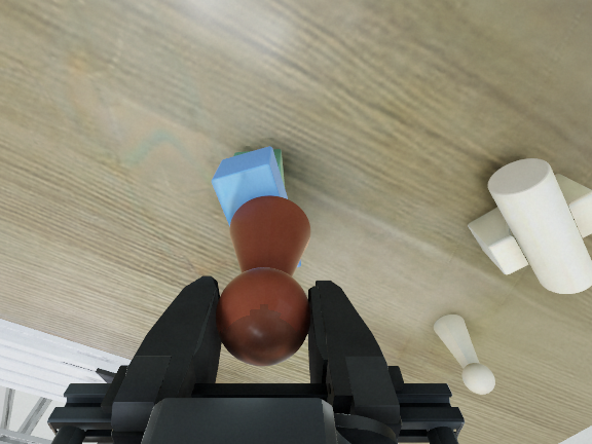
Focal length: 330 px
Query: what is distance between the plain pawn at x=481, y=384 and the blue block at x=238, y=186
Report lengths in millimetres.
Result: About 216 mm
Query: Say whether the plain pawn at x=481, y=384 is located less than 500 mm from the camera that shot this. (yes/no)
Result: Yes
Query: How far off is point x=358, y=368 from whoever took this picture? Report lengths in millimetres.
Result: About 81 mm
